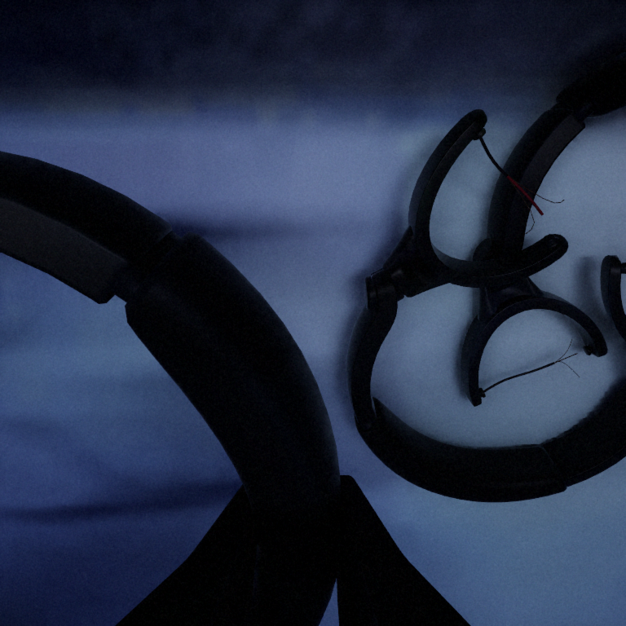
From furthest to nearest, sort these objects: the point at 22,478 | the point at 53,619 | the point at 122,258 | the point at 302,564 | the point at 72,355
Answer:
the point at 53,619
the point at 22,478
the point at 72,355
the point at 302,564
the point at 122,258

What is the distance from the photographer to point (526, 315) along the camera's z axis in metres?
0.234

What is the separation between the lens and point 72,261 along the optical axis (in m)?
0.069

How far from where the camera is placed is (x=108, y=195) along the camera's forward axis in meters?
0.080

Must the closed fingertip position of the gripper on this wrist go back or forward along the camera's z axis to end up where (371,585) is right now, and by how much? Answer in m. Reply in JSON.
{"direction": "back", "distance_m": 0.045}

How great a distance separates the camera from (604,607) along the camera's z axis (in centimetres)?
30.7

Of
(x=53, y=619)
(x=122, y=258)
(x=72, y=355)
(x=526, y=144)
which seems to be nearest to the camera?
(x=122, y=258)

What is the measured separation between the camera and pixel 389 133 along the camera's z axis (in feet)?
0.667

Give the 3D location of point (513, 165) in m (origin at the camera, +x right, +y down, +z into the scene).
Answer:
(0.085, -0.063, 0.195)

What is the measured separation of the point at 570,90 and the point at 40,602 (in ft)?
1.350

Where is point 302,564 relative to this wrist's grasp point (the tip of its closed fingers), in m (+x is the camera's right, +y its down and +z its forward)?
(0.002, 0.007, -0.018)

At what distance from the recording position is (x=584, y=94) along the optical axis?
177mm

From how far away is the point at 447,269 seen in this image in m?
0.188

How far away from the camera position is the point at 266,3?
18.5cm

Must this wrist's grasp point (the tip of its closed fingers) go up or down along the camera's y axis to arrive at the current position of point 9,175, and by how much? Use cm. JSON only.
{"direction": "up", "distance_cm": 6.6}

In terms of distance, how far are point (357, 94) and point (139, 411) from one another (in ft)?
0.634

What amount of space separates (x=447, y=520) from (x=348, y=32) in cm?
26.8

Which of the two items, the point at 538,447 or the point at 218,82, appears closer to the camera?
the point at 218,82

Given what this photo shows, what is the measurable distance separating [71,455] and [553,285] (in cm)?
27.5

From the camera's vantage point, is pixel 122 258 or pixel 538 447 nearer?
pixel 122 258

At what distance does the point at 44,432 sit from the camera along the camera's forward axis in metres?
0.253

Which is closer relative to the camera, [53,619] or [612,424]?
[612,424]

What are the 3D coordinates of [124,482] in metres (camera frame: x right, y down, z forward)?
(-0.110, 0.099, 0.266)

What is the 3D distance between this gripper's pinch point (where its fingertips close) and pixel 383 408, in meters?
0.127

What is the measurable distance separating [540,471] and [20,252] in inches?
9.99

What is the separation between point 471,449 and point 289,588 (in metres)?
0.184

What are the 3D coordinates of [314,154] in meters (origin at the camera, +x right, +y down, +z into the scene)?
(0.001, -0.071, 0.206)
